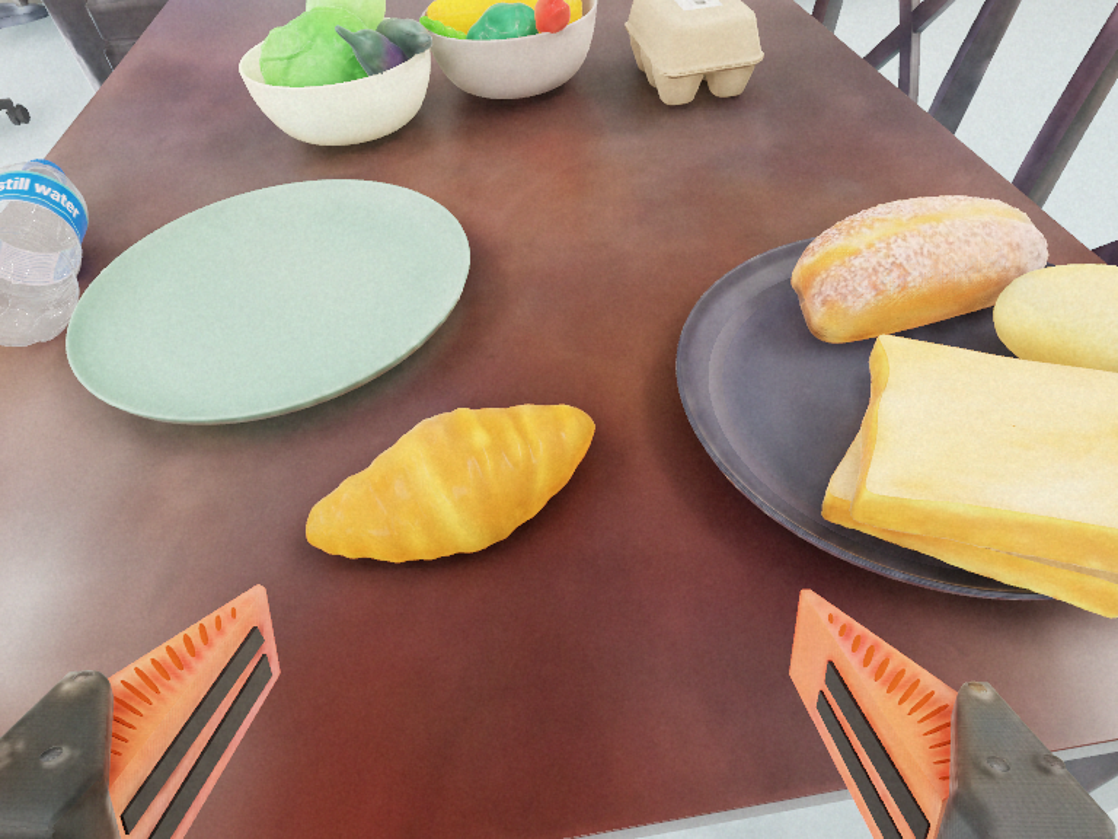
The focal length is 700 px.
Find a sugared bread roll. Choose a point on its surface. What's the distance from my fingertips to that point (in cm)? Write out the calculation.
Where the fingertips would meet: pixel (539, 586), depth ≈ 19.8 cm
Sugared bread roll: pixel (859, 270), depth ≈ 37.5 cm
Ahead = object depth - fingertip depth = 37.5 - 19.8 = 17.7 cm
Right of the fingertips ≈ 16.7 cm
Down from the fingertips ≈ -12.7 cm
Straight-line distance = sqrt(ahead^2 + right^2 + down^2) = sqrt(17.7^2 + 16.7^2 + (-12.7)^2) = 27.4 cm
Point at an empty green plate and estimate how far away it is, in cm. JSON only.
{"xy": [251, 264], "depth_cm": 51.4}
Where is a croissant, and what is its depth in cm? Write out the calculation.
Location: (392, 514)
Edge pixels: (361, 557), (561, 405)
Size in the image = sqrt((561 - 361)^2 + (557 - 405)^2) = 251 px
True size ≈ 12.1 cm
Distance from the camera = focal length * true size / size in the image = 700 * 12.1 / 251 = 33.7 cm
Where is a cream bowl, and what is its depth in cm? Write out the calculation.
Location: (380, 102)
Edge pixels: (250, 92), (423, 99)
Size in the image = sqrt((423 - 250)^2 + (99 - 92)^2) = 173 px
True size ≈ 14.6 cm
Distance from the camera = focal length * true size / size in the image = 700 * 14.6 / 173 = 59.1 cm
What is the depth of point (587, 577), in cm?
32.3
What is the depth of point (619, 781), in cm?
26.3
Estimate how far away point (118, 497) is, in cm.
37.8
